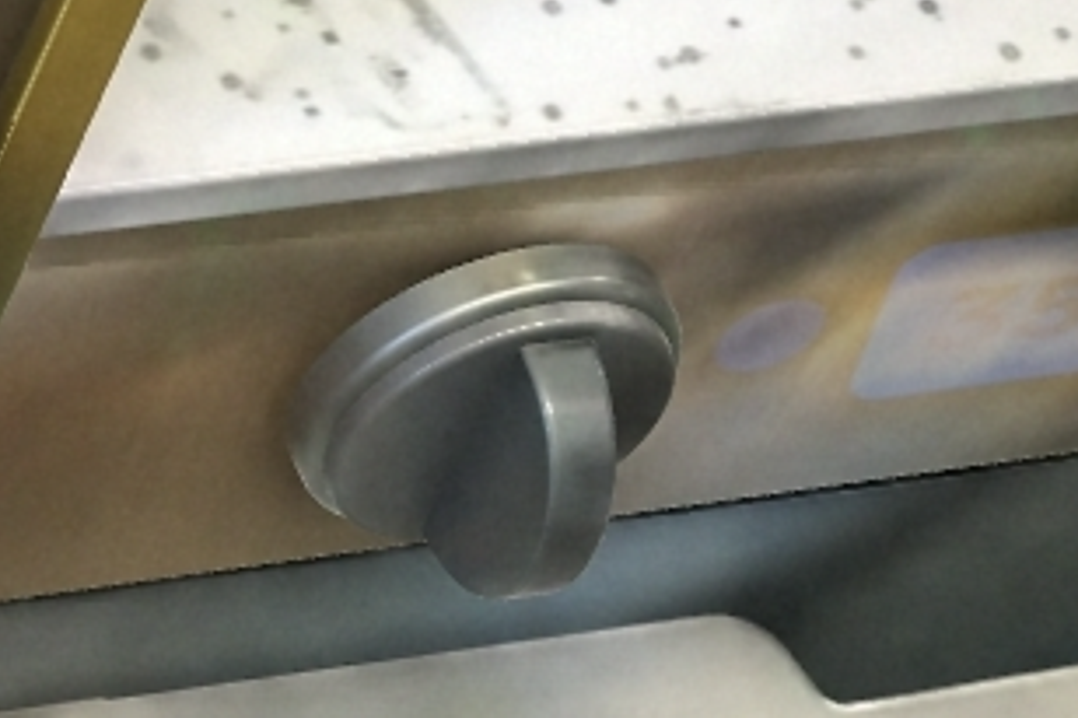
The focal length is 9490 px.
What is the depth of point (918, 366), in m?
1.311
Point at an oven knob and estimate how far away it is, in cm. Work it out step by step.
Pixel: (481, 411)
Edges: (392, 370), (615, 482)
Apparent size = √((615 - 392)² + (482 - 370)²) = 250 px
Real size ≈ 3.3 cm
Distance = focal length × real size / apparent size = 9490 × 3.3 / 250 = 125.3 cm
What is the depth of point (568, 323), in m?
1.238
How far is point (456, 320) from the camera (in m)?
1.234
